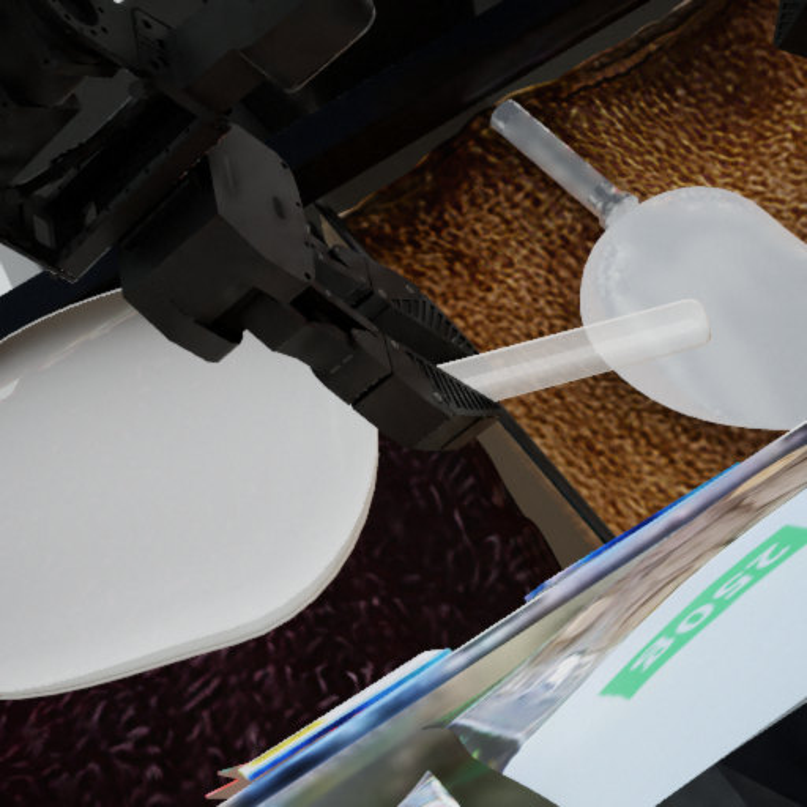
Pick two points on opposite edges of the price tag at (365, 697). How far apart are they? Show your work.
True size ≈ 6.7 cm
Edges: (242, 776), (442, 649)
Size in the image = √((442 − 242)² + (776 − 649)²) = 237 px
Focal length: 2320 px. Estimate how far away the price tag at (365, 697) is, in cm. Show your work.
Depth = focal length × true size / size in the image = 2320 × 6.7 / 237 = 65.6 cm
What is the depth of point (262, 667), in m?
1.224
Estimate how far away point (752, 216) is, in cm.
125.6
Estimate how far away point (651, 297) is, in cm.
123.4
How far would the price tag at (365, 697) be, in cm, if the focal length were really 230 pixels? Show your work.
Depth = focal length × true size / size in the image = 230 × 6.7 / 237 = 6.5 cm
